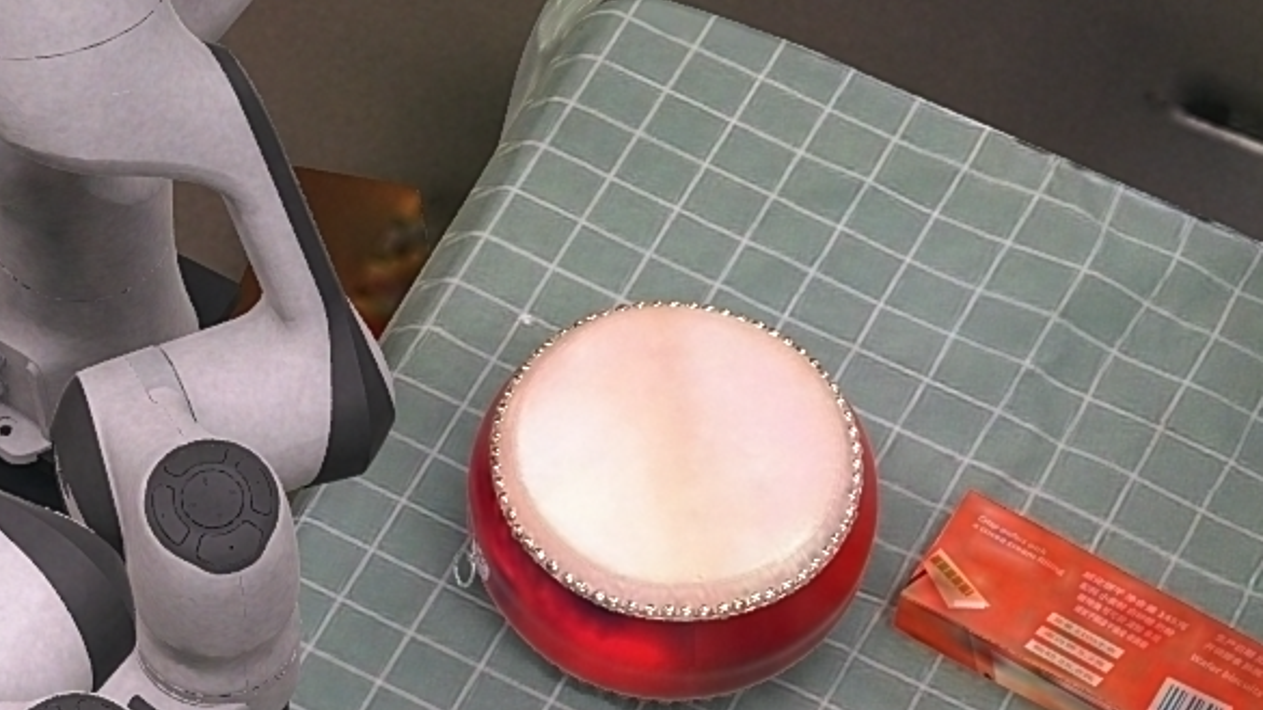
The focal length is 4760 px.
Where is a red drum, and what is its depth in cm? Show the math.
Location: (625, 469)
Endpoints: (473, 446), (867, 558)
Apparent size = √((867 − 473)² + (558 − 446)²) = 410 px
Real size ≈ 24.2 cm
Distance from the camera = focal length × real size / apparent size = 4760 × 24.2 / 410 = 281.0 cm
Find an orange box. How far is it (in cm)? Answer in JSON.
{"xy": [1041, 596], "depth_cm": 285.5}
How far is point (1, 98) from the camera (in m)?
2.344
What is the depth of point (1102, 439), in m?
2.959
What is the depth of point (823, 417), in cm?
280.7
